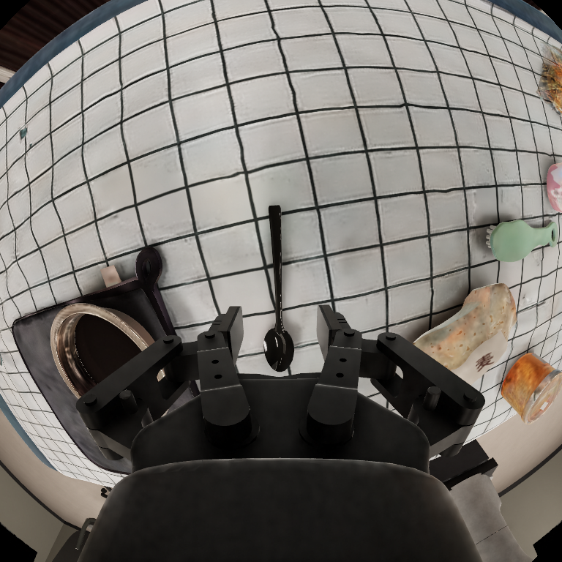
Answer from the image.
Judging from the image, how far is the green brush at pixel (x=508, y=248) from the black spoon at pixel (x=280, y=338)?
a: 163 millimeters b: 490 millimeters c: 235 millimeters d: 339 millimeters
c
What is the distance between the camera and pixel (x=17, y=338)?
a: 216 millimeters b: 373 millimeters
a
How far do you reckon pixel (x=279, y=428) is from pixel (x=334, y=399)?
17 millimeters.
